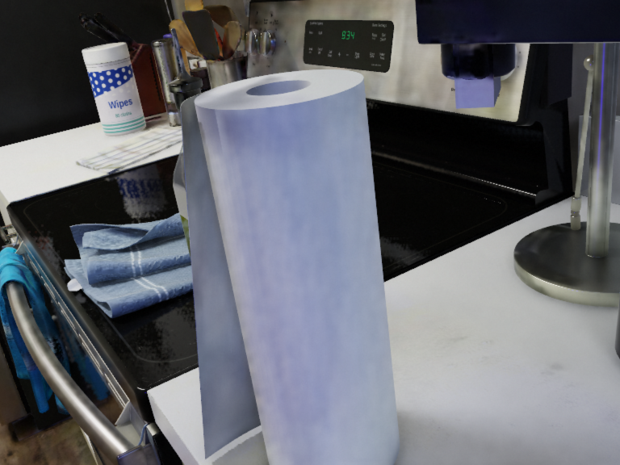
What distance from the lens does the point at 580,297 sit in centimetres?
62.9

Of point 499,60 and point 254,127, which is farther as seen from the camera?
point 254,127

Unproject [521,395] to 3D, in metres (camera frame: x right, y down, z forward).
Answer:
(0.172, 0.133, 0.524)

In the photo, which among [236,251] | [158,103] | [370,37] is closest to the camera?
[236,251]

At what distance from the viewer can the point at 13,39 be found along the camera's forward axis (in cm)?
167.6

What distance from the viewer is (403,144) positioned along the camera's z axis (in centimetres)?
109.1

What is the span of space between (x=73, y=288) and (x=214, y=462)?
0.400m

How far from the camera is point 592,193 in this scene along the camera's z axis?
657 mm

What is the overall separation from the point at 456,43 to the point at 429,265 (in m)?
0.517

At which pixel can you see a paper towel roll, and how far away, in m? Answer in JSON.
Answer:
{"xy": [312, 219], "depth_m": 0.369}

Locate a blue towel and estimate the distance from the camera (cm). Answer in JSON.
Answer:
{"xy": [108, 272], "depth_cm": 80.1}

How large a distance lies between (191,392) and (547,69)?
57.4cm

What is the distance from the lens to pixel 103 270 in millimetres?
799

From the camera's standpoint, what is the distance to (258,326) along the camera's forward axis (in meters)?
0.410

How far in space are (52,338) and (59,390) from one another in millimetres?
366

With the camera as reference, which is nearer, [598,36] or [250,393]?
[598,36]

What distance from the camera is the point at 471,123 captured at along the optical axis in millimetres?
945

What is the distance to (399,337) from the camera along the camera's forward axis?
2.042 ft

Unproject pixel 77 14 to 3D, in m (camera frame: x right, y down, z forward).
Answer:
(-0.633, -0.593, 1.745)

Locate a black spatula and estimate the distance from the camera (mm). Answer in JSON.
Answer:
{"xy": [205, 42], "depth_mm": 1376}

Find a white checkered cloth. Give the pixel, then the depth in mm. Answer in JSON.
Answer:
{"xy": [123, 152], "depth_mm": 1402}
